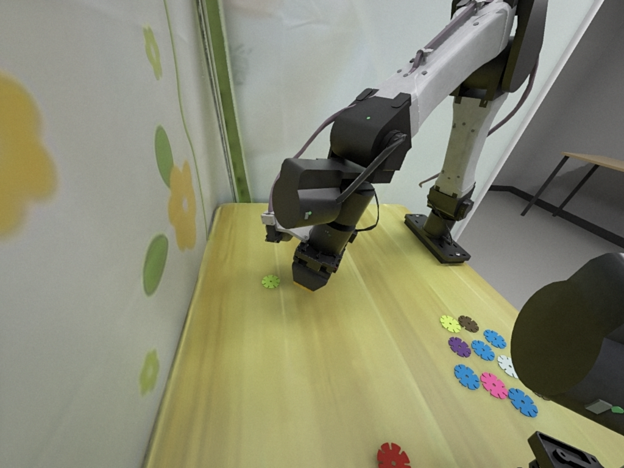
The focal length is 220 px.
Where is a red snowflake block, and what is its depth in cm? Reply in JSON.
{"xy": [390, 456], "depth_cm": 23.0}
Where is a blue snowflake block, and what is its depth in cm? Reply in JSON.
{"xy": [486, 353], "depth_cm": 35.1}
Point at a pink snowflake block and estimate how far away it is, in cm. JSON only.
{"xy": [490, 387], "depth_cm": 31.0}
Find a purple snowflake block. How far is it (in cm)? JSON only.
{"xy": [456, 348], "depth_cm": 35.3}
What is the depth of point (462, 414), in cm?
28.1
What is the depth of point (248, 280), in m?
0.42
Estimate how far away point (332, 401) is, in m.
0.28
